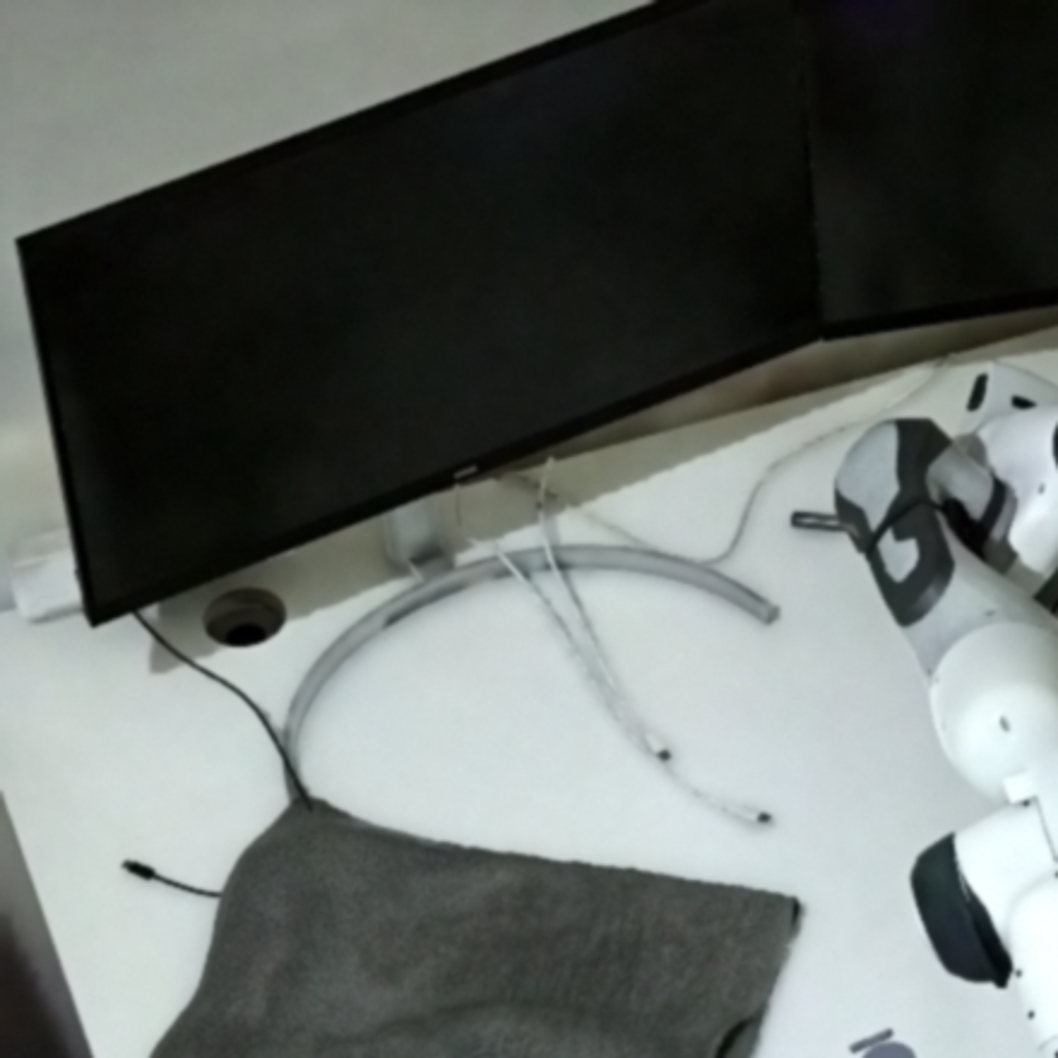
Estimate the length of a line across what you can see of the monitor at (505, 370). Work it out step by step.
True span ≈ 60.6 cm
Edge pixels: (69, 533), (812, 257)
Span in the image = √((812 − 69)² + (533 − 257)²) = 793 px
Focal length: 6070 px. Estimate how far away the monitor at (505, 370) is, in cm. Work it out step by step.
Distance = focal length × true span / span in the image = 6070 × 60.6 / 793 = 463.9 cm
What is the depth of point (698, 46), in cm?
439.9
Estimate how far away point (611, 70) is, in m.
4.371
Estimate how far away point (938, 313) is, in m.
4.647
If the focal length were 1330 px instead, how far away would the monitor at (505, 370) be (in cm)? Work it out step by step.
Distance = focal length × true span / span in the image = 1330 × 60.6 / 793 = 101.6 cm
